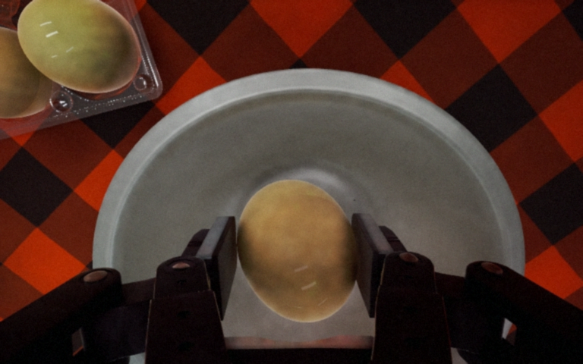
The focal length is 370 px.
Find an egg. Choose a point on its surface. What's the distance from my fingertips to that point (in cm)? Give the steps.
Where the fingertips would meet: pixel (293, 237), depth ≈ 14.6 cm
Egg: pixel (309, 283), depth ≈ 11.1 cm
Ahead = object depth - fingertip depth = 11.1 - 14.6 = -3.5 cm
Right of the fingertips ≈ 0.5 cm
Down from the fingertips ≈ 0.9 cm
Distance = sqrt(ahead^2 + right^2 + down^2) = sqrt((-3.5)^2 + 0.5^2 + 0.9^2) = 3.6 cm
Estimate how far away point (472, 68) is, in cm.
21.0
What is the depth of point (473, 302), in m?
0.087
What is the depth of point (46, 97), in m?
0.189
